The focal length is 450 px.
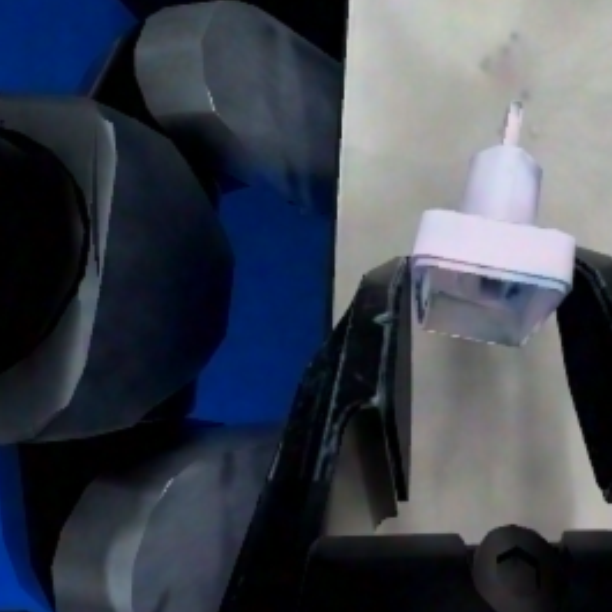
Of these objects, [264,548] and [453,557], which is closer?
[453,557]

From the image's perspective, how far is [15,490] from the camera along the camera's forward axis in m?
0.23

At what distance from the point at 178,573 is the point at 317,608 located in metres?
0.22

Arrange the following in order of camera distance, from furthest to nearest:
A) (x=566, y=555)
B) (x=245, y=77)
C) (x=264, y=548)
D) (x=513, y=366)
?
(x=245, y=77)
(x=513, y=366)
(x=264, y=548)
(x=566, y=555)

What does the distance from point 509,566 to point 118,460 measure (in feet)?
0.78

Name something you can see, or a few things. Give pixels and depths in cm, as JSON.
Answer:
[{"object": "white plug housing", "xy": [518, 280], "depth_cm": 6.5}]

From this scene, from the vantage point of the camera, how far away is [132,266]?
19.6 centimetres

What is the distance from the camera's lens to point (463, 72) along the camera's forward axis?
150mm

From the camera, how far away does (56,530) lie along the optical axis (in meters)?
0.23

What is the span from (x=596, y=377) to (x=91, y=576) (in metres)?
0.22

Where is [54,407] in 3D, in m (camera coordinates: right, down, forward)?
(-0.072, 0.033, 0.184)

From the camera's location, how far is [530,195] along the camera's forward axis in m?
0.07

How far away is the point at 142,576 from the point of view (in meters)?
0.21

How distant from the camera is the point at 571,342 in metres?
0.07

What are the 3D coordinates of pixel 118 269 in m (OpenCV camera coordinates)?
(-0.057, -0.014, 0.192)

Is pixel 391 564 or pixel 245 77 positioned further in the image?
pixel 245 77

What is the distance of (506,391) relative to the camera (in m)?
0.13

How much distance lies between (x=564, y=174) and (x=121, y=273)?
0.540ft
